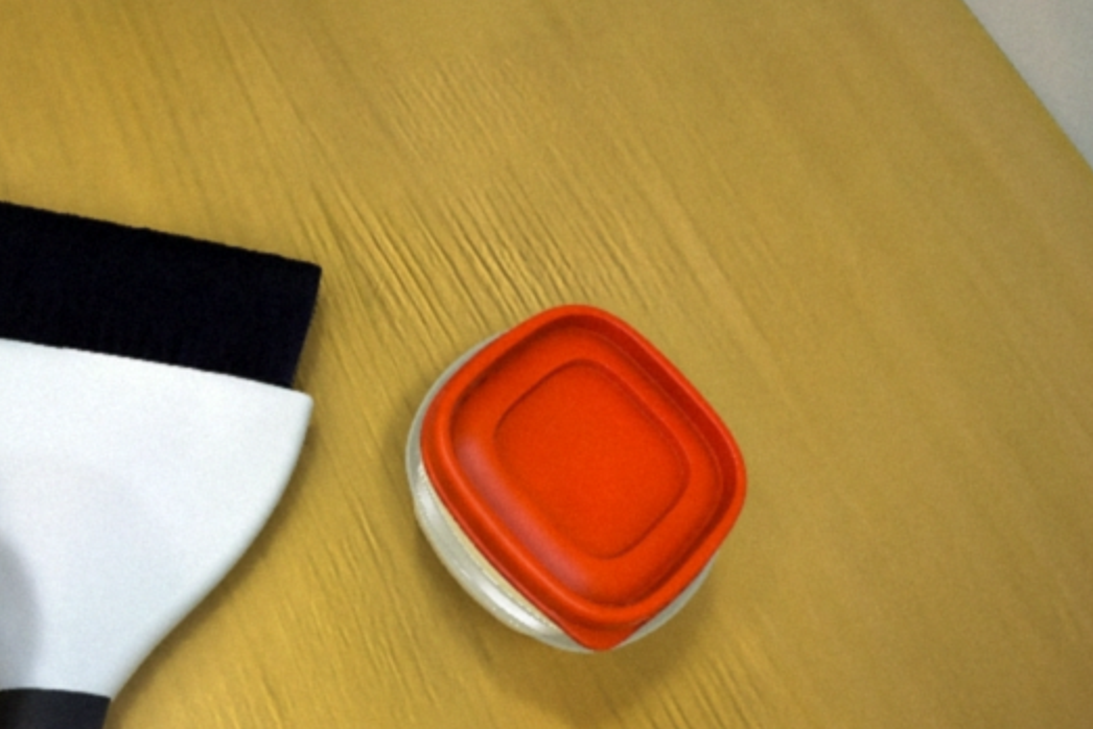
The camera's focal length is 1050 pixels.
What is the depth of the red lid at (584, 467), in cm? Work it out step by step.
Real size ≈ 11.3 cm
Endpoints: (472, 355), (695, 578)
Apparent size = √((695 - 472)² + (578 - 355)²) = 315 px
Distance = focal length × real size / apparent size = 1050 × 11.3 / 315 = 37.7 cm
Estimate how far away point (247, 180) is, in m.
0.488
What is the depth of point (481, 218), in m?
0.526
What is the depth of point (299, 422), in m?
0.417
